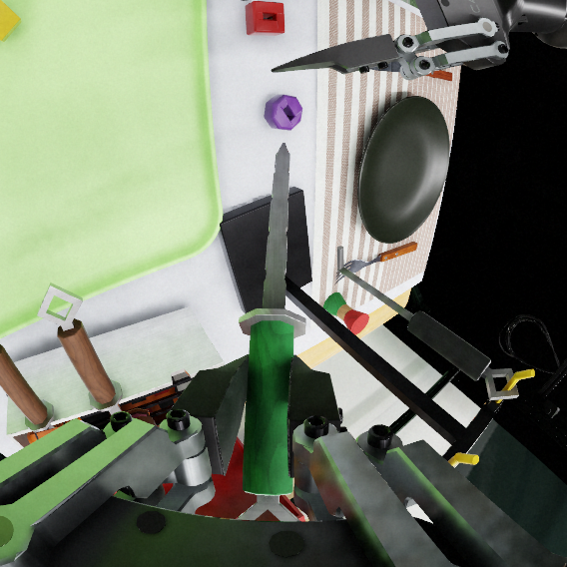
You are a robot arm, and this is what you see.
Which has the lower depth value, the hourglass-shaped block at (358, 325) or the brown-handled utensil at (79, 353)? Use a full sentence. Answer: In the comparison between the hourglass-shaped block at (358, 325) and the brown-handled utensil at (79, 353), the closer to the camera is the brown-handled utensil.
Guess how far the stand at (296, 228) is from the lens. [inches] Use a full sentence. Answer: The stand at (296, 228) appears at a camera distance of 11.8 in.
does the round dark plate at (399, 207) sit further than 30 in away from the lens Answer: Nope.
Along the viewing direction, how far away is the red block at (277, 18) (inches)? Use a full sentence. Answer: The red block at (277, 18) has a depth from the camera of 6.8 in.
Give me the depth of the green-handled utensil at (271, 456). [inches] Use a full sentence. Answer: Along the camera's viewing axis, the green-handled utensil at (271, 456) is 3.6 in out.
